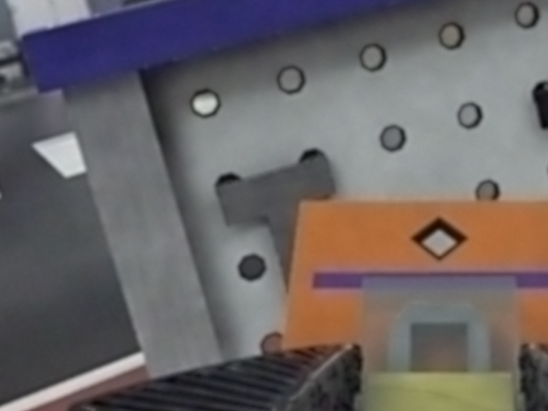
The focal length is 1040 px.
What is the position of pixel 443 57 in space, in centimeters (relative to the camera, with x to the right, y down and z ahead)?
(5.0, -4.4, 30.5)

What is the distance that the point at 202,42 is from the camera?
28.3cm

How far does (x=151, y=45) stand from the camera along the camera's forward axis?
0.28 m

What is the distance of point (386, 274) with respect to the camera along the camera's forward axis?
0.19m

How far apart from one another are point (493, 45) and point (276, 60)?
0.07m

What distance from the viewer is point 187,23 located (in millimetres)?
281

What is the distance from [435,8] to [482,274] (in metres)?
0.14

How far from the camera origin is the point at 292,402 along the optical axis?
128 mm

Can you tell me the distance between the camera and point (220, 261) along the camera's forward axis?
30.8 cm

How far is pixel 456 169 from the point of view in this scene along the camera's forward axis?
1.028 ft

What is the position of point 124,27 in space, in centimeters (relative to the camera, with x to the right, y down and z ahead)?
(-3.9, -4.7, 27.9)

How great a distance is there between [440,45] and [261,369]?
0.18 m

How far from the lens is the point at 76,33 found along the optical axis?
278 mm

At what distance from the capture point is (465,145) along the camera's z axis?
1.024 feet

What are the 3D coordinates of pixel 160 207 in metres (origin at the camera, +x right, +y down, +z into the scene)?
(-0.030, 0.000, 0.294)

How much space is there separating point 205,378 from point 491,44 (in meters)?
0.19

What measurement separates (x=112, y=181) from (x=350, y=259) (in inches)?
4.49
